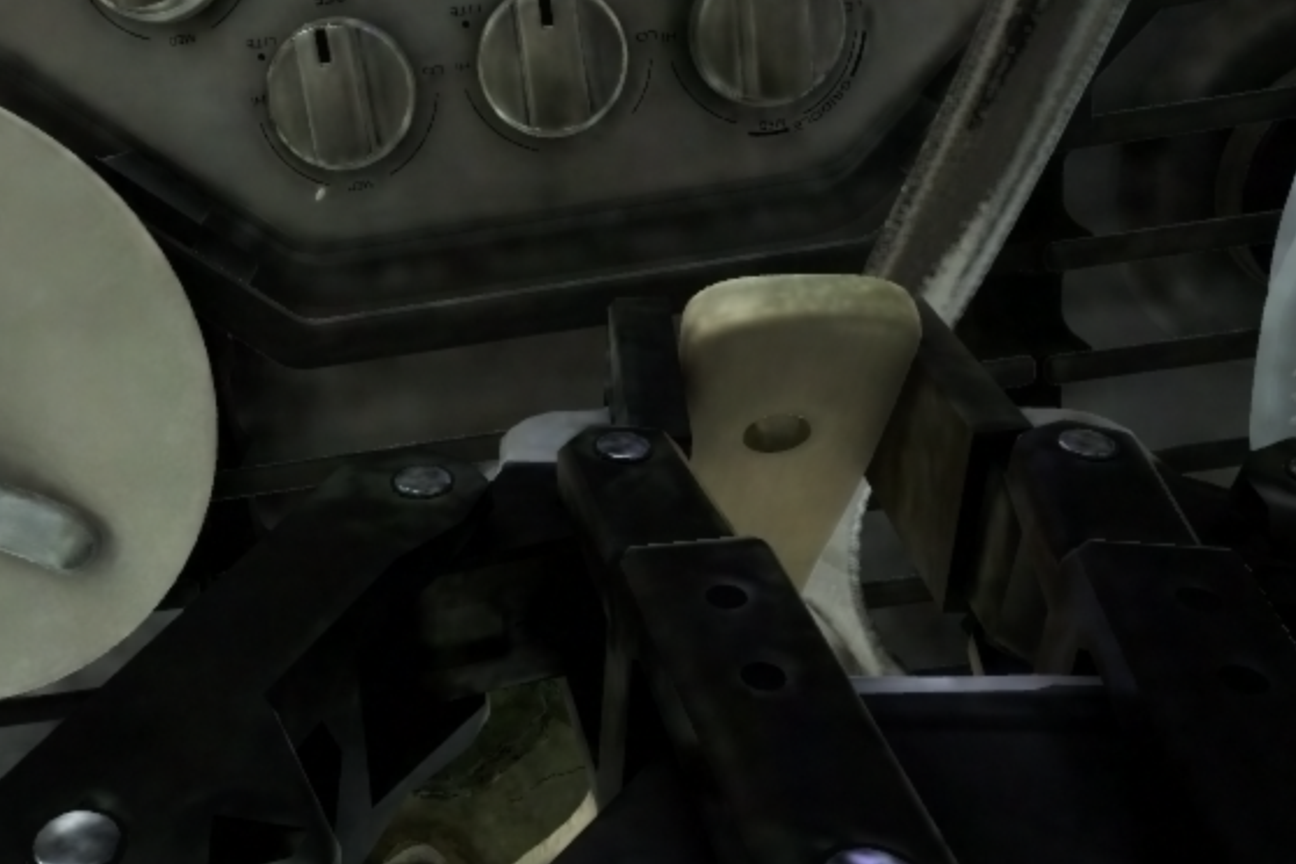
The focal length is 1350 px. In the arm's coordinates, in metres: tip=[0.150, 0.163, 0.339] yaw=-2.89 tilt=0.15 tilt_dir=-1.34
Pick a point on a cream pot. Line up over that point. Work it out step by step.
Cream pot: pixel (978, 135)
Going straight down, the gripper lands at: (594, 115)
Error right in the picture: about 0.062 m
Error up in the picture: about 0.014 m
Picture right, in the arm's axes = (cos(yaw), sin(yaw)) = (cos(-2.89), sin(-2.89)) = (-0.969, -0.249)
Picture up, in the arm's axes = (-sin(yaw), cos(yaw)) = (0.249, -0.969)
Move = error right * picture right + error up * picture up = 0.062 * (-0.969, -0.249) + 0.014 * (0.249, -0.969) = (-0.057, -0.029) m
New position = tip + move = (0.150, 0.163) + (-0.057, -0.029) = (0.093, 0.134) m
Length of the move = sqrt((-0.057)^2 + (-0.029)^2) = 0.064 m
Lined up already (within 0.02 m)? 0.064 >= 0.02, so no
